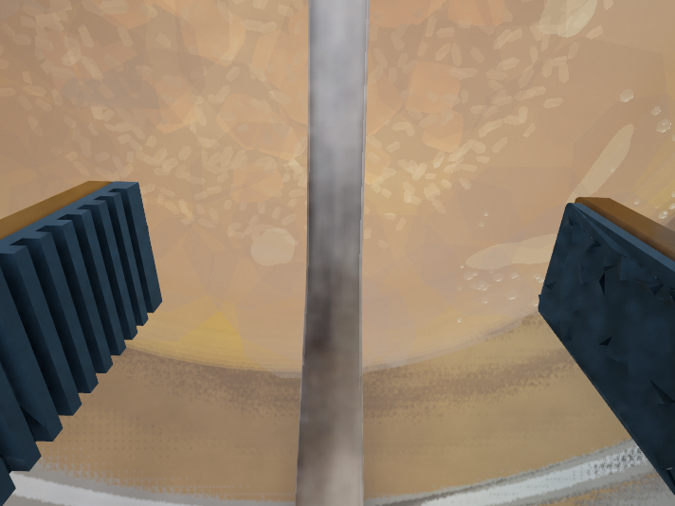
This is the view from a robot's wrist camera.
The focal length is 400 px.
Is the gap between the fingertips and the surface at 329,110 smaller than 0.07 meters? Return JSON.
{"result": true}
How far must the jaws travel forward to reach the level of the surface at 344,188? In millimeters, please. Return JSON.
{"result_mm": 16}
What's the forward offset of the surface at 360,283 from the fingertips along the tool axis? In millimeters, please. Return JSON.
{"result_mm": 12}
